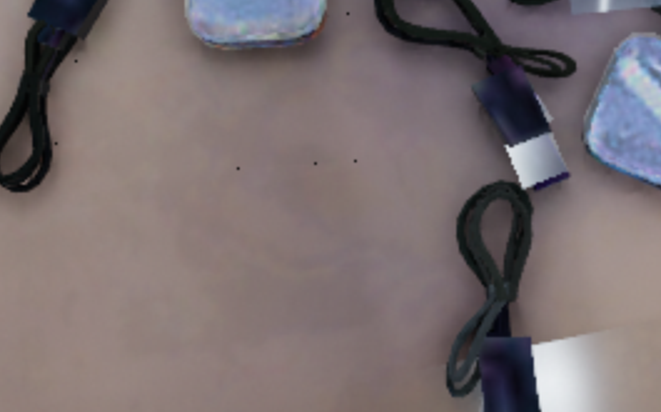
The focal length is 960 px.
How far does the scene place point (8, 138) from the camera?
28.8 centimetres

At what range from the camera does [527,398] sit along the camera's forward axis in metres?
0.252

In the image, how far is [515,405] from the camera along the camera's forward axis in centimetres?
25.2

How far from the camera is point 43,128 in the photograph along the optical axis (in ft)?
0.915

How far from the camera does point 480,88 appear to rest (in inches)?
10.41

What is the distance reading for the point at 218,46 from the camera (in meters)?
0.280

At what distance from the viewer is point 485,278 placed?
260 millimetres

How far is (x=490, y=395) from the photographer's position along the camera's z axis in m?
0.253
